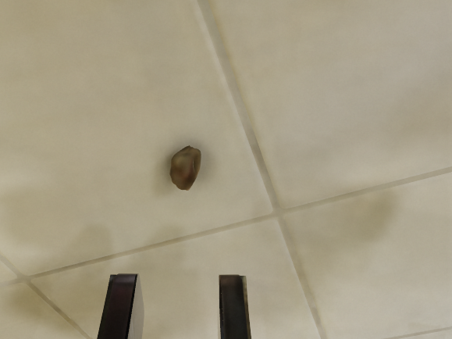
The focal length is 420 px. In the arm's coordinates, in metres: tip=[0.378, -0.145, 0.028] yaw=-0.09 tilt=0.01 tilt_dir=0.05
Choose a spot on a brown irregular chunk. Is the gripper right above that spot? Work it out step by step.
Brown irregular chunk: at (184, 178)
Spot straight below the gripper: (181, 196)
Gap right in the picture ≈ 0.002 m
Gap up in the picture ≈ 0.015 m
Picture right, in the arm's axes = (cos(yaw), sin(yaw)) = (cos(-0.09), sin(-0.09)) = (0.996, -0.090)
Picture up, in the arm's axes = (-sin(yaw), cos(yaw)) = (0.090, 0.996)
Move = gap right · picture right + gap up · picture up = 0.002 · (0.996, -0.090) + 0.015 · (0.090, 0.996) = (0.003, 0.015) m
Target = tip + move = (0.378, -0.145) + (0.003, 0.015) = (0.381, -0.130) m
Length of the move = √(0.003² + 0.015²) = 0.015 m
Lined up (within 0.02 m)? 0.015 < 0.02, so yes
